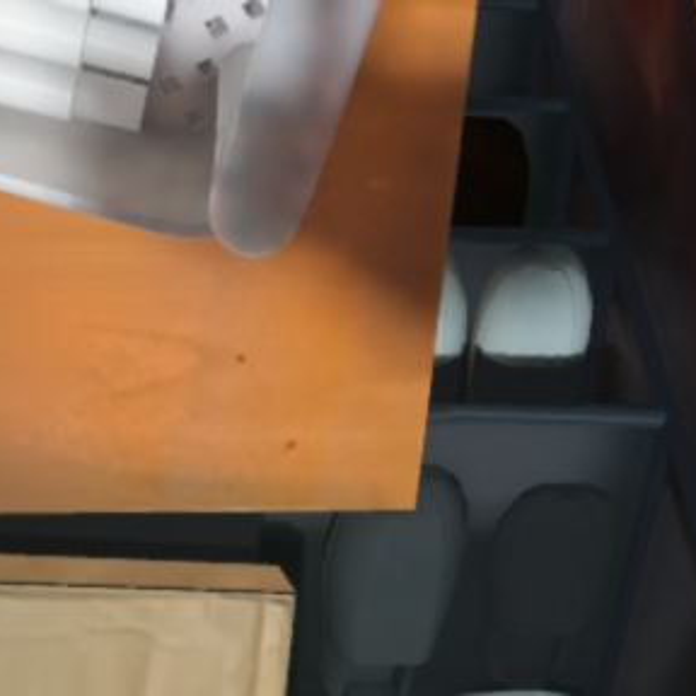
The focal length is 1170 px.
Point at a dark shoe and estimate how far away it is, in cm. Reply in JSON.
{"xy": [523, 612], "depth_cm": 74.8}
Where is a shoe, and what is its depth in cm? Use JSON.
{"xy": [530, 368], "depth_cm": 81.0}
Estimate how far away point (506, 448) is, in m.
0.69
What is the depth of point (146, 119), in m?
0.37
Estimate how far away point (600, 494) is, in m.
0.71
